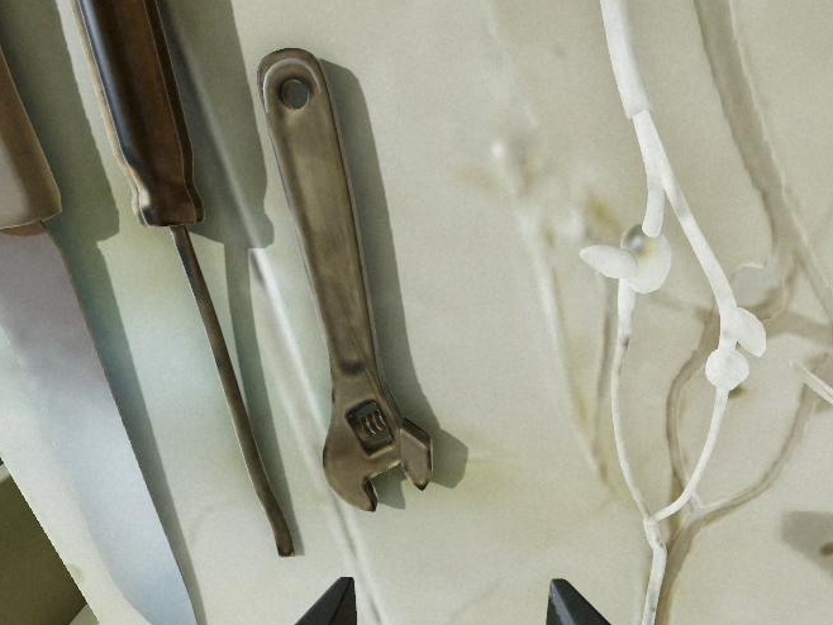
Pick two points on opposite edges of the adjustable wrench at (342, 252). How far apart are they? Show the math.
Physical size ≈ 14.8 cm
Opposite edges: (308, 51), (380, 472)
Size in the image = sqrt((380 - 308)^2 + (472 - 51)^2) = 427 px
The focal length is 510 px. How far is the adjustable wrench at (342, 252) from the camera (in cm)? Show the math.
Distance from the camera = focal length * physical size / size in the image = 510 * 14.8 / 427 = 17.7 cm
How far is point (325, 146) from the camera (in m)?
0.167
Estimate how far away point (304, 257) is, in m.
0.181
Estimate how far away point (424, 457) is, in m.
0.206
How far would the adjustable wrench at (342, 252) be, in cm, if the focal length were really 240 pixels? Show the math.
Distance from the camera = focal length * physical size / size in the image = 240 * 14.8 / 427 = 8.3 cm
